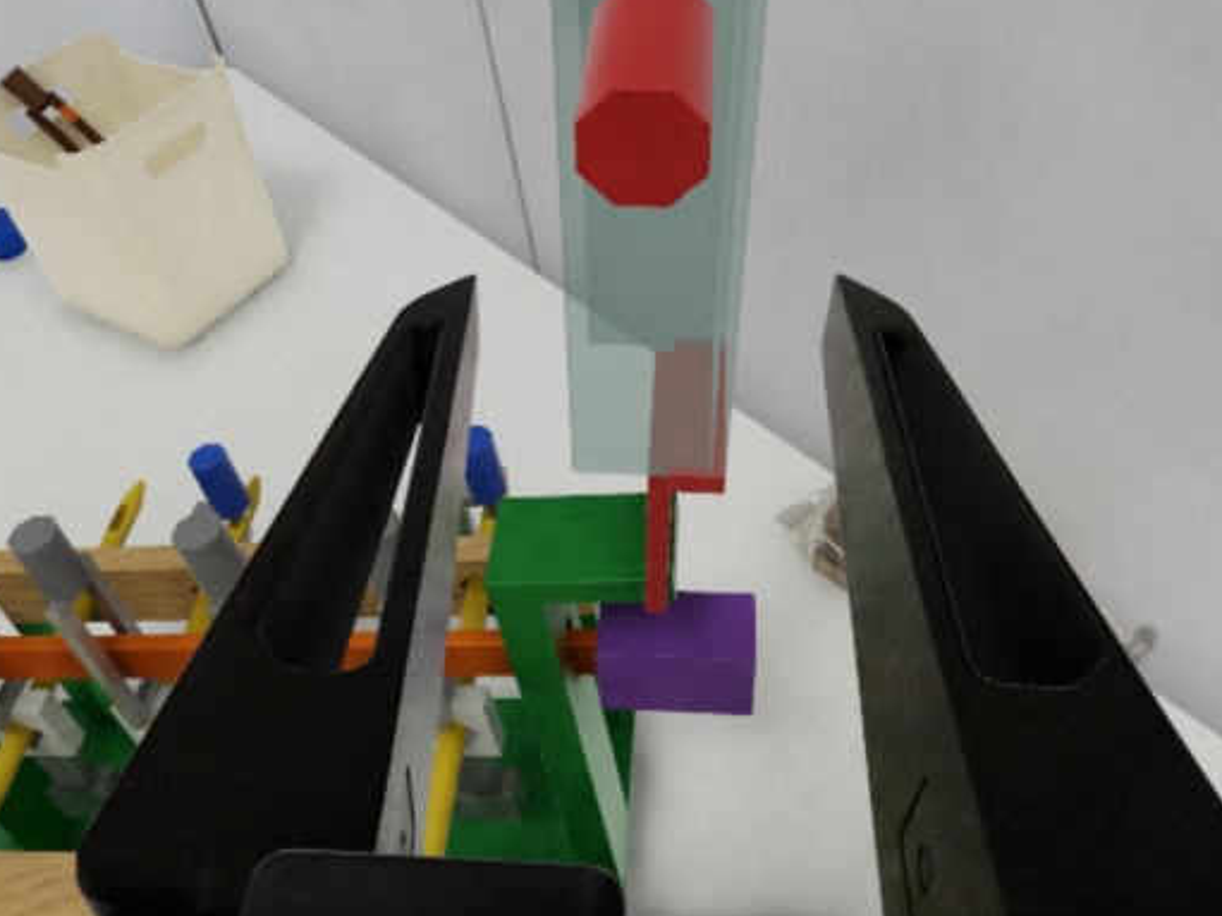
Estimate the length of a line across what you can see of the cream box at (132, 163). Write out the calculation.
Real span ~ 16.9 cm
Edge pixels: (58, 45), (225, 310)
Apparent span = sqrt((225 - 58)**2 + (310 - 45)**2) = 313 px
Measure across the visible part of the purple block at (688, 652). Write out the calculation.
Real span ~ 3.8 cm
Edge pixels: (596, 652), (755, 652)
Apparent span = 755 - 596 = 159 px
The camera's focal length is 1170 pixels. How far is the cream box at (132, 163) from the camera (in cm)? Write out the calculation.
Depth = focal length * real span / apparent span = 1170 * 16.9 / 313 = 63.2 cm
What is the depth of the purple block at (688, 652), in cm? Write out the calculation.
Depth = focal length * real span / apparent span = 1170 * 3.8 / 159 = 28.0 cm
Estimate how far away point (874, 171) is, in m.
0.376
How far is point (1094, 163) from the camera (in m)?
0.305
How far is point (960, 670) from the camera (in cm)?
7.8
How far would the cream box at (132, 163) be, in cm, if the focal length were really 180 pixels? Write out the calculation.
Depth = focal length * real span / apparent span = 180 * 16.9 / 313 = 9.7 cm
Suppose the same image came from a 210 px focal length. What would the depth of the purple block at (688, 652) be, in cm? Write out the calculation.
Depth = focal length * real span / apparent span = 210 * 3.8 / 159 = 5.0 cm
